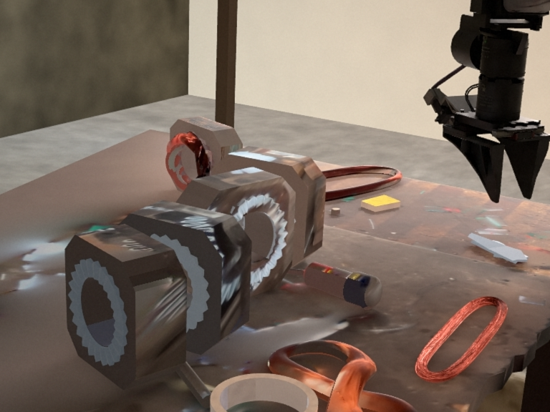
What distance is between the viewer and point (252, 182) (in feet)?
3.440

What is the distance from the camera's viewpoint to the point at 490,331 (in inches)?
39.58

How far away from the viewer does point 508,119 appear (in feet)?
3.948

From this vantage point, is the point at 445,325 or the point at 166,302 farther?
the point at 445,325

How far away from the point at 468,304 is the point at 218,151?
46.3 cm

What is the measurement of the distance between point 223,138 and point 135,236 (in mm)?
497

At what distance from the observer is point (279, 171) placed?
113.5 centimetres

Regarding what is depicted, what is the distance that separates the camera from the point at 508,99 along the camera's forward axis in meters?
1.195

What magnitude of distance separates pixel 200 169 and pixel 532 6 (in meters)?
0.521

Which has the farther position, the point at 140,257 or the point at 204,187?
the point at 204,187

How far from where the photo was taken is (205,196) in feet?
3.349

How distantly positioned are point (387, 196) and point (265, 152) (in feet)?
1.107

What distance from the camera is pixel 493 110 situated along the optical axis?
1202 mm

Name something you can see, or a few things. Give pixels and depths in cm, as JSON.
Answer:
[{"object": "octagonal block", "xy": [136, 295], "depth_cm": 82.5}, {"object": "tape roll", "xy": [268, 382], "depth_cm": 85.7}, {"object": "small yellow block", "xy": [383, 200], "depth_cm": 143.3}]

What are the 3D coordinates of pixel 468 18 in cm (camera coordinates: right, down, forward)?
(25.9, -25.2, 126.1)

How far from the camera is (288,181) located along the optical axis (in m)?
1.133

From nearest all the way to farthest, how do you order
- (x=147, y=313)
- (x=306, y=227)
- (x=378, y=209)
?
(x=147, y=313)
(x=306, y=227)
(x=378, y=209)

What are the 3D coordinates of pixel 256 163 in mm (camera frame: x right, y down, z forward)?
(-22, -52, 1149)
